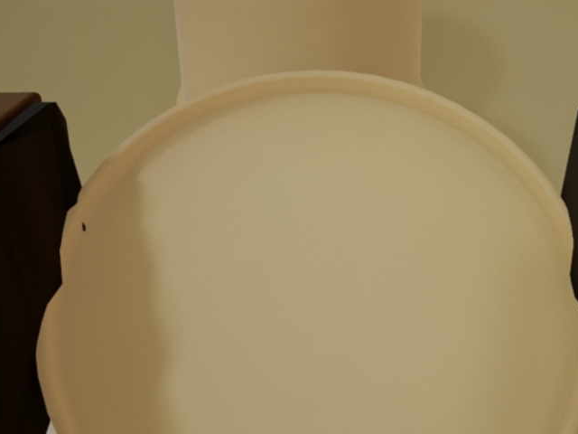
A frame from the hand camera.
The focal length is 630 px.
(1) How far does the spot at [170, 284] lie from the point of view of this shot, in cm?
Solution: It's about 6.2 cm away.
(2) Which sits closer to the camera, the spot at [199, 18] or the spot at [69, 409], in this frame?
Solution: the spot at [69, 409]
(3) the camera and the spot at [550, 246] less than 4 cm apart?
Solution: No.
